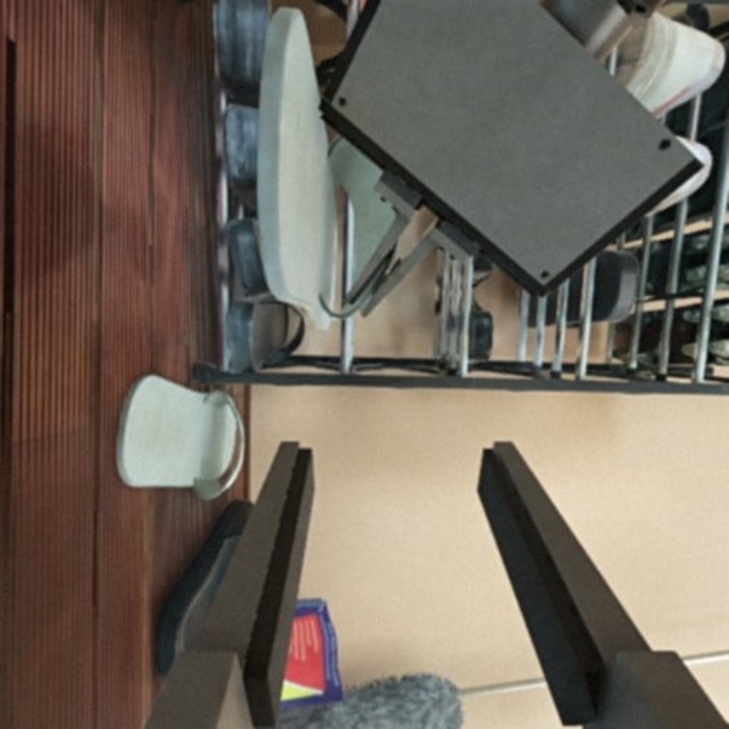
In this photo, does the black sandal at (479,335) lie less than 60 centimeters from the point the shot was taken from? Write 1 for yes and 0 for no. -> 1
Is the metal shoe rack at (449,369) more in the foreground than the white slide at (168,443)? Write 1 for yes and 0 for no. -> 0
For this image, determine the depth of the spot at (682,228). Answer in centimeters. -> 51.4
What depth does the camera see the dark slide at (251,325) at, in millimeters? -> 449
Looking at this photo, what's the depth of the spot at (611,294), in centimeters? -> 43.7
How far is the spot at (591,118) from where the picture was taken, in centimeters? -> 16.7
